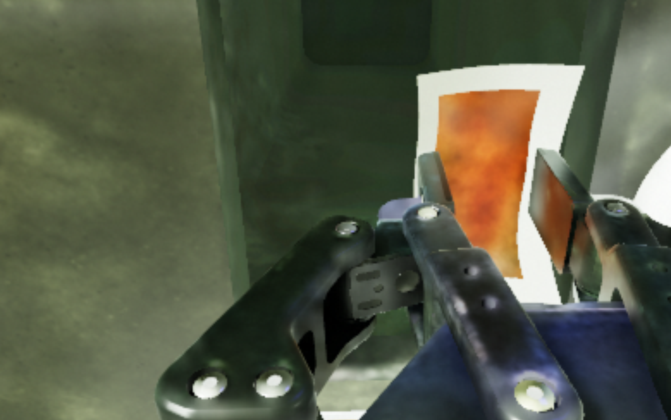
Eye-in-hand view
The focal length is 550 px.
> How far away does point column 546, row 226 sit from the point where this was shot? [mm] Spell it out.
One hundred fifty-two millimetres.
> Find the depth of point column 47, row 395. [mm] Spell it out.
Two hundred fifty-two millimetres.
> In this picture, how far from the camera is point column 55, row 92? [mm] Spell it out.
One hundred eighty-seven millimetres.
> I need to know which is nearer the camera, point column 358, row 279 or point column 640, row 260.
Point column 640, row 260.
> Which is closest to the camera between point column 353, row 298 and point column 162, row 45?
Point column 353, row 298.
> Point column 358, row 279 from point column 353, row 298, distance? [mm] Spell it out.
Five millimetres.
